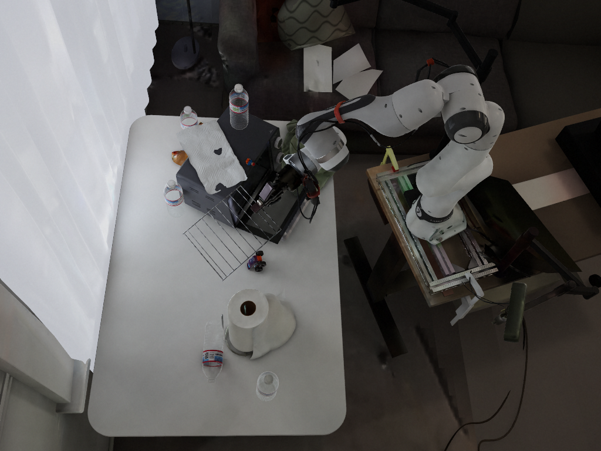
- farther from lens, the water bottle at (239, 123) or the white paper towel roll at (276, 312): water bottle
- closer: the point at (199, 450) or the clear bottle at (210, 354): clear bottle at (210, 354)
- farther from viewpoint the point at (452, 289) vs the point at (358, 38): point at (358, 38)
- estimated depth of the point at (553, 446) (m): 2.49
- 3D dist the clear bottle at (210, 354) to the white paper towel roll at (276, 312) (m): 0.27
